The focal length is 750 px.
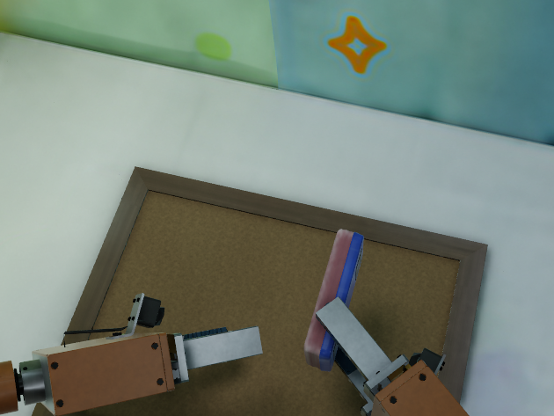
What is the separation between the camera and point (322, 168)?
86.0 centimetres

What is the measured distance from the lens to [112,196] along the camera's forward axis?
864 mm

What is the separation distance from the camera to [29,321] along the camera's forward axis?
2.638 ft

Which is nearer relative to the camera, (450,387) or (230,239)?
(450,387)

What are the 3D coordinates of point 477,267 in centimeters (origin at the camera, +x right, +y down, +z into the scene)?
(20.9, 6.2, 77.8)

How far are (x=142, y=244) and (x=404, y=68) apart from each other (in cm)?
34.6

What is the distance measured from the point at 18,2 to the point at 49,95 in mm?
122

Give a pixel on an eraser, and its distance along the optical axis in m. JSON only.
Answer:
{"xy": [346, 273], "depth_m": 0.619}

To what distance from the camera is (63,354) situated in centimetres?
53.9

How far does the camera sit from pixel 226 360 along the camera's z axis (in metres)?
0.614

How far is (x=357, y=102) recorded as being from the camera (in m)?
0.891

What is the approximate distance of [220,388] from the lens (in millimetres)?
745

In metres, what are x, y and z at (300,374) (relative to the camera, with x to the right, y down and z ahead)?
(0.023, 0.165, 0.745)

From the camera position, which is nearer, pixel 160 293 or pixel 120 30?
pixel 160 293

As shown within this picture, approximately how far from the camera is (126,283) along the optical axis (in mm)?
802

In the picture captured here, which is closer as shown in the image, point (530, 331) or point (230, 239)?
point (530, 331)

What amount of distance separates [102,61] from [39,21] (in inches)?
3.70

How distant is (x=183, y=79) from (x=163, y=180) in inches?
5.93
